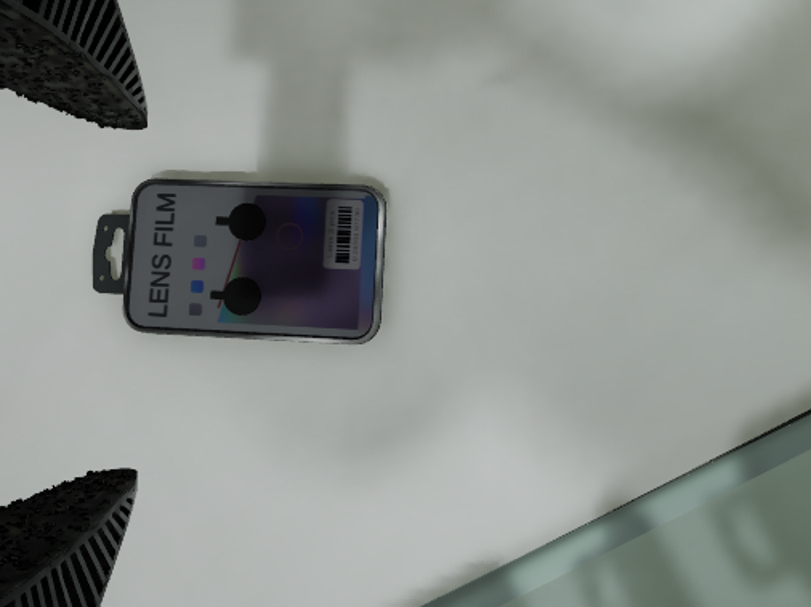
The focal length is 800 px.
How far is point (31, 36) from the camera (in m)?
0.136
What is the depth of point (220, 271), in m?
0.279
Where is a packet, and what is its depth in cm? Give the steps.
Location: (289, 234)
Opposite edges: (93, 255), (384, 265)
Size in the image = sqrt((384 - 93)^2 + (265 - 255)^2) = 291 px
True size: about 10.8 cm
Depth = focal length * true size / size in the image = 800 * 10.8 / 291 = 29.7 cm
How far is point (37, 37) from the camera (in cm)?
13.6
